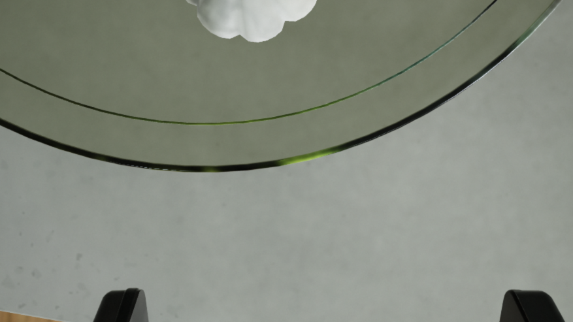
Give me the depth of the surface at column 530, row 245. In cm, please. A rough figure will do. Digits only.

33

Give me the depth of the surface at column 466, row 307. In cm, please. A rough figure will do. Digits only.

33

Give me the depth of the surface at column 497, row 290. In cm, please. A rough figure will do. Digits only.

33

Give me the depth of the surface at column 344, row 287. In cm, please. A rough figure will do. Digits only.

33

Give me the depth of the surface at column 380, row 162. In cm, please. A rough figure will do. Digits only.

32

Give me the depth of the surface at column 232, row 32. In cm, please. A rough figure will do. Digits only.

19

